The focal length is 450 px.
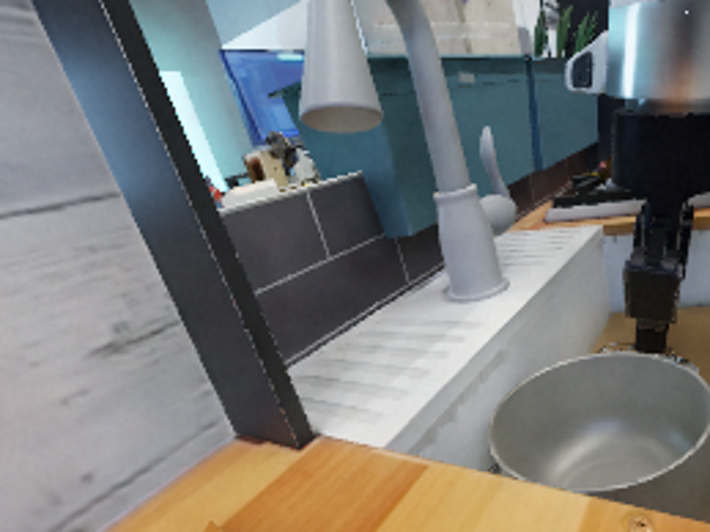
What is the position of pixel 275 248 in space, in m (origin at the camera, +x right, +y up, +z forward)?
(-0.041, 0.011, 0.295)

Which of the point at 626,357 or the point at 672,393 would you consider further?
the point at 626,357

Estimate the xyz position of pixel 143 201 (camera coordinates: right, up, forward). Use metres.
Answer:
(-0.076, 0.025, 0.208)

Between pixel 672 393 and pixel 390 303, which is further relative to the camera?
pixel 390 303

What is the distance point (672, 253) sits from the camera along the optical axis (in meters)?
0.221

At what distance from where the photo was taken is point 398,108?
12.49 inches

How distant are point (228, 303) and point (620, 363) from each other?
21.8 cm

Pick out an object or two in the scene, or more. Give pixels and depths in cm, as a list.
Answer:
- gray faucet lever (500, 226): 32.1 cm
- gray faucet spout (335, 31): 21.6 cm

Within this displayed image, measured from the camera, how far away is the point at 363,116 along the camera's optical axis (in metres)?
0.220

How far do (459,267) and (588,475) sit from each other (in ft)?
0.514

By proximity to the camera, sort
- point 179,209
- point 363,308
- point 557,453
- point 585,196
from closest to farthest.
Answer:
point 179,209 < point 557,453 < point 363,308 < point 585,196

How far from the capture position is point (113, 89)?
190 mm

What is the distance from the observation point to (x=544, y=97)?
48.3 cm

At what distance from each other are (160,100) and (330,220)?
5.96 inches

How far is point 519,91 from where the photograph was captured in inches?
17.39

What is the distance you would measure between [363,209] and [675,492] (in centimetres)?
26.1

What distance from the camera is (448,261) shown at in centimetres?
31.2

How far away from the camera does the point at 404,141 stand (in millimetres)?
323
